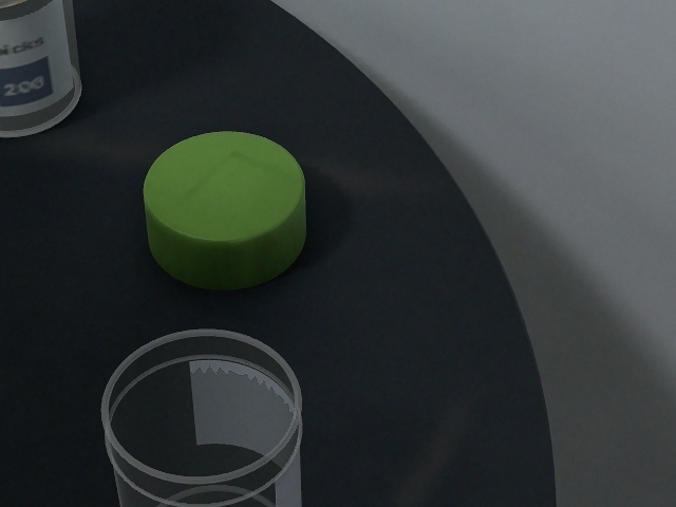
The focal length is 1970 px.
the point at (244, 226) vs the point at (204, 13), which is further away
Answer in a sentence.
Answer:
For the point at (244, 226) versus the point at (204, 13), the deeper object is the point at (204, 13).
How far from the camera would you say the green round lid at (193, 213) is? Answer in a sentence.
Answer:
Seen from the camera, the green round lid at (193, 213) lies at a depth of 590 mm.
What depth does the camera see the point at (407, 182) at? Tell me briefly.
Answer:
The point at (407, 182) sits 633 mm from the camera.
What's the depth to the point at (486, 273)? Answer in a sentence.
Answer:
In this image, the depth of the point at (486, 273) is roughly 604 mm.
